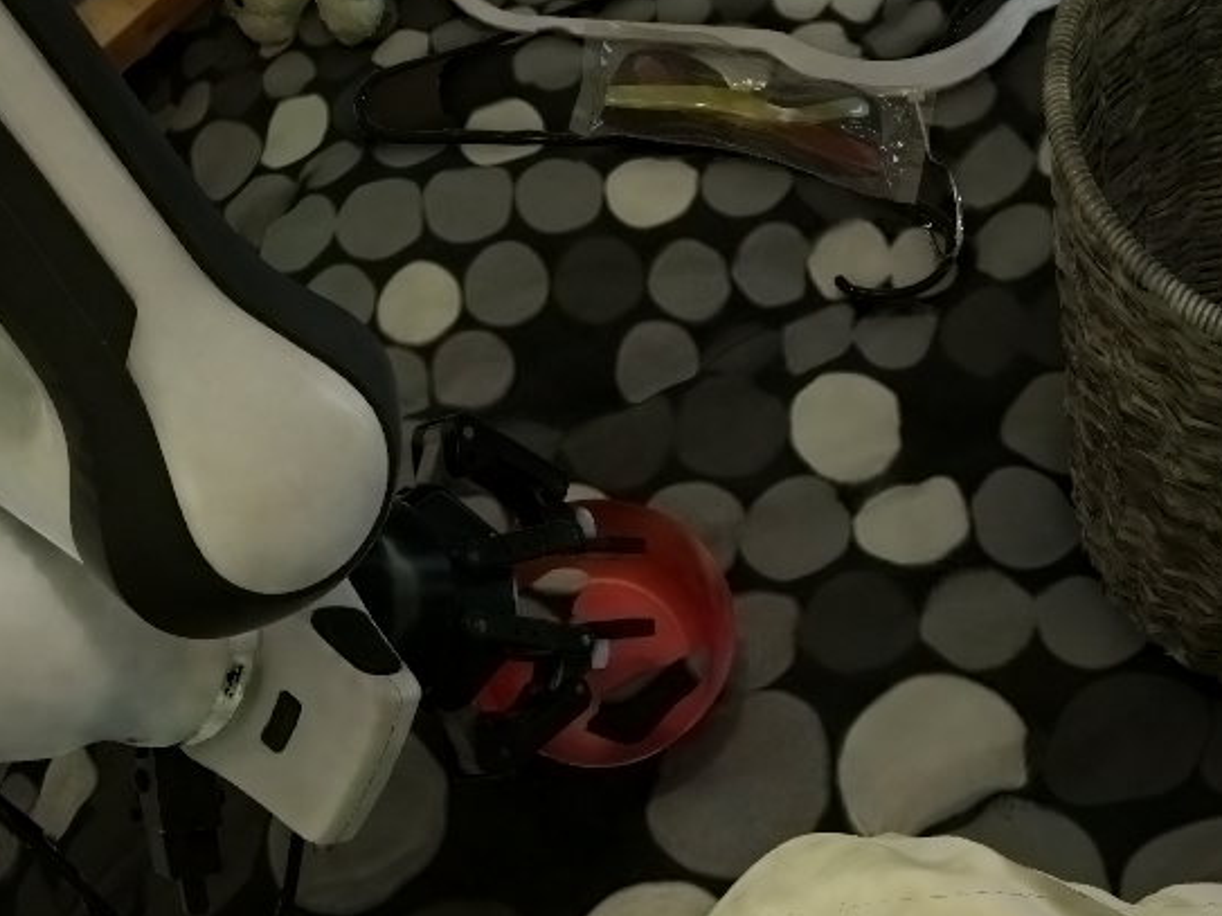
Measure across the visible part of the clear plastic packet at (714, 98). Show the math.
Real span ≈ 16.7 cm
Endpoints: (583, 71), (926, 143)
Apparent span = √((926 − 583)² + (143 − 71)²) = 350 px
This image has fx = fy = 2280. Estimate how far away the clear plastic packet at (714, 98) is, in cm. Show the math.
Depth = focal length × real span / apparent span = 2280 × 16.7 / 350 = 108.8 cm
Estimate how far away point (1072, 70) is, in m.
0.857
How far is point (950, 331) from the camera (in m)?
1.067
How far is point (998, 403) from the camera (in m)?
1.063
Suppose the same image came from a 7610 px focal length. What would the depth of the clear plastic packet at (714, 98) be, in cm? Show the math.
Depth = focal length × real span / apparent span = 7610 × 16.7 / 350 = 363.1 cm
